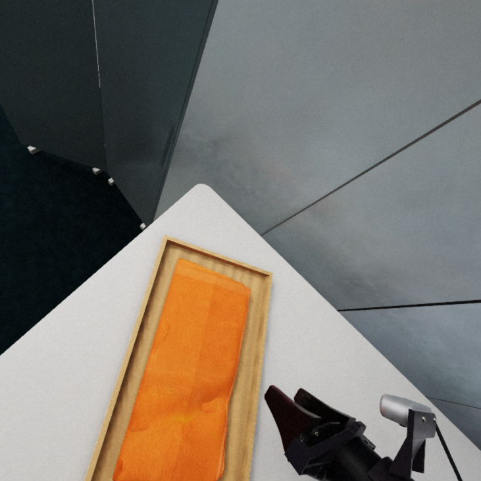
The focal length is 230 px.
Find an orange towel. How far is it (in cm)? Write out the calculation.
Pixel: (192, 343)
Edge pixels: (144, 369), (230, 394)
Apparent size = √((230 - 144)² + (394 - 369)²) = 90 px
Real size ≈ 16.3 cm
Depth = focal length × real size / apparent size = 230 × 16.3 / 90 = 41.7 cm
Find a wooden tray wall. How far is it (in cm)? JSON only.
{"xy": [169, 240], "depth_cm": 46.7}
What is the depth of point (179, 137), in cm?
63.0
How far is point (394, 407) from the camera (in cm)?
22.9
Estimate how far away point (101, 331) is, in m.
0.40
